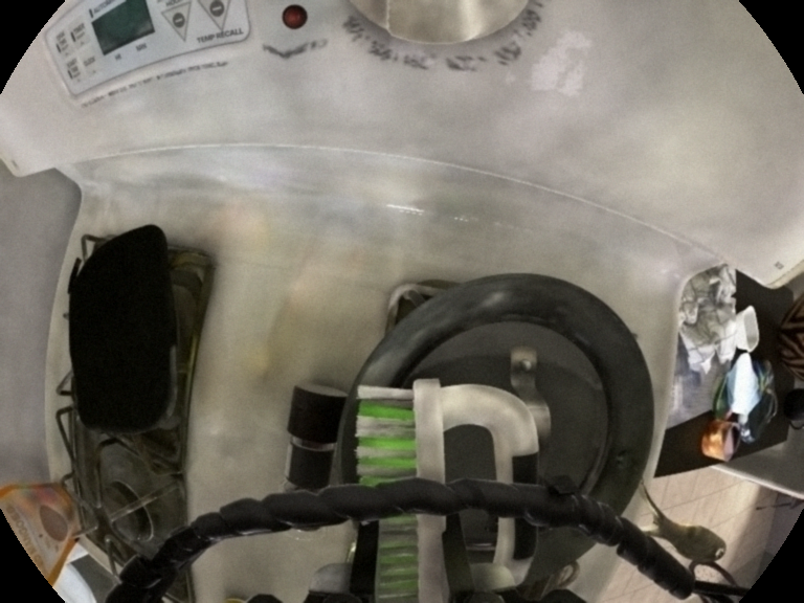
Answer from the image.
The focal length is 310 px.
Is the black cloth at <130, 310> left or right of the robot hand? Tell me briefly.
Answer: Easy: left.
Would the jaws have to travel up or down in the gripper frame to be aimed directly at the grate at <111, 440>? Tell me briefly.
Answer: Go down.
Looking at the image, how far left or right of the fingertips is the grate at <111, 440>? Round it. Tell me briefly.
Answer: I'd say 0.32 meters to the left.
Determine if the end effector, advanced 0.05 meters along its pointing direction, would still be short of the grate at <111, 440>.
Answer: Yes.
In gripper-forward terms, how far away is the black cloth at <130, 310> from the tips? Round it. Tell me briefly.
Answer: 0.12 meters or so.
